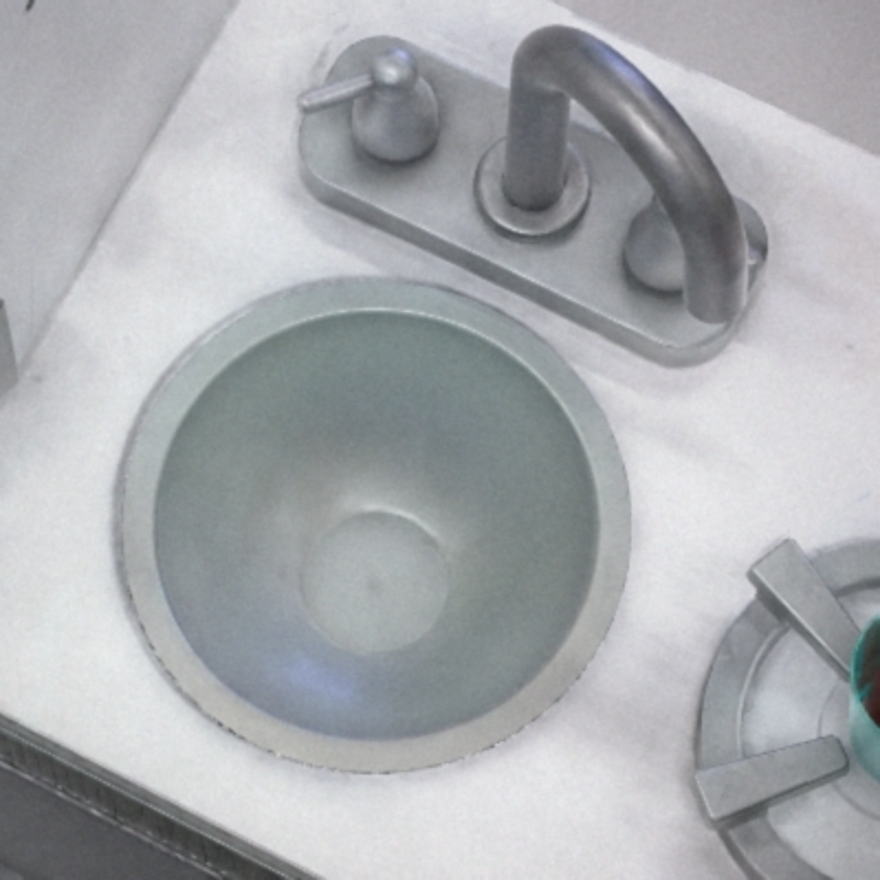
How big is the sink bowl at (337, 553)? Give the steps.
True size ~ 16.4 cm
Opposite edges: (121, 528), (631, 528)
Size in pixels = 631 - 121 = 510 px
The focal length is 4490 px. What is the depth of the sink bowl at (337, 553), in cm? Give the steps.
Depth = focal length * true size / size in pixels = 4490 * 16.4 / 510 = 144.4 cm
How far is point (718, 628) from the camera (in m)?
1.43
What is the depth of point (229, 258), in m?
1.48
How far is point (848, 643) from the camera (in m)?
1.40
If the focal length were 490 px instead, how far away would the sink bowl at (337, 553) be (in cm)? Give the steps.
Depth = focal length * true size / size in pixels = 490 * 16.4 / 510 = 15.8 cm
